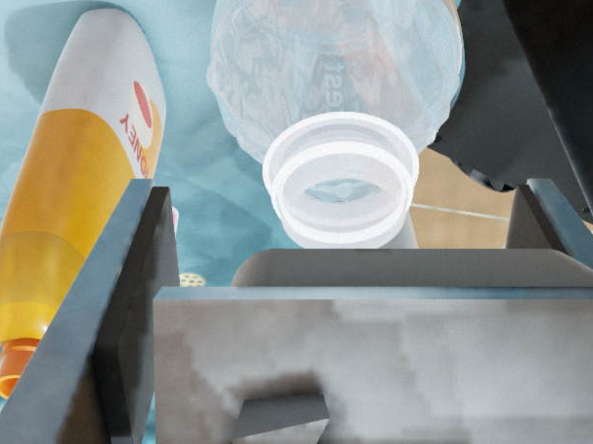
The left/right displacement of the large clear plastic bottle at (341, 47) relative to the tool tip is 0.3 cm to the right.
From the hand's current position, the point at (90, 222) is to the left.
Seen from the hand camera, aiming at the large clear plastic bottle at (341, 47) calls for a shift up.
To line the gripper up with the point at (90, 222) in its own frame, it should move 10.1 cm to the left and 9.6 cm down.
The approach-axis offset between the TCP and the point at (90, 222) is 14.7 cm.
